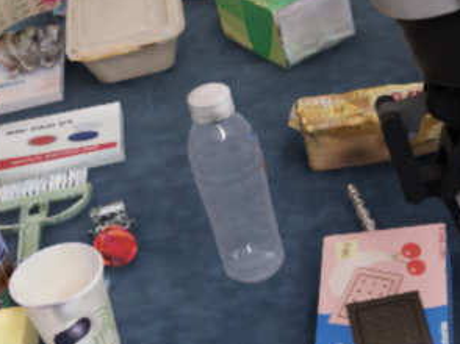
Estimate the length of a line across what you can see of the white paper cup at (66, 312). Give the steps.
Physical size ≈ 6.1 cm
Edge pixels: (39, 331), (105, 286)
Size in the image = √((105 − 39)² + (331 − 286)²) = 80 px
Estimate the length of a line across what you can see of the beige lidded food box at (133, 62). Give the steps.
Physical size ≈ 9.5 cm
Edge pixels: (95, 75), (176, 48)
Size in the image = √((176 − 95)² + (75 − 48)²) = 85 px
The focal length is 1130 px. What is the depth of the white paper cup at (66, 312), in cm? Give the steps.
Distance = focal length × physical size ÷ size in the image = 1130 × 6.1 ÷ 80 = 86.2 cm
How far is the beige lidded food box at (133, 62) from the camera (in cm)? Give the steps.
Distance = focal length × physical size ÷ size in the image = 1130 × 9.5 ÷ 85 = 126.3 cm
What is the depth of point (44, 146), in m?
1.15
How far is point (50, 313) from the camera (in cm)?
85.0
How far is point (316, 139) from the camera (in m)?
1.03
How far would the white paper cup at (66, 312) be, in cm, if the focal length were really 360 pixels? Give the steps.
Distance = focal length × physical size ÷ size in the image = 360 × 6.1 ÷ 80 = 27.4 cm
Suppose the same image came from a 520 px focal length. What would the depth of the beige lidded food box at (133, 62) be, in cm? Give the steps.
Distance = focal length × physical size ÷ size in the image = 520 × 9.5 ÷ 85 = 58.1 cm
